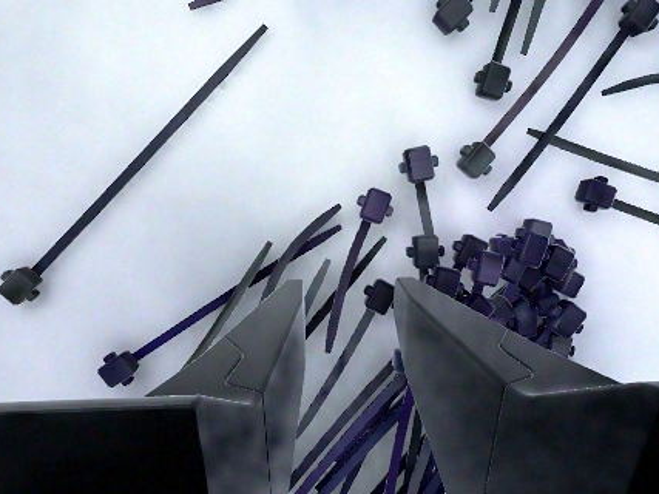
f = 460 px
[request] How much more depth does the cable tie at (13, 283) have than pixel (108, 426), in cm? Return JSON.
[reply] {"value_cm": 9.2}
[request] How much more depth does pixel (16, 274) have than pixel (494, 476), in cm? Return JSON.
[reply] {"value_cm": 6.3}
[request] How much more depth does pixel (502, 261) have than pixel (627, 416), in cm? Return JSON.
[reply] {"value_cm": 8.7}
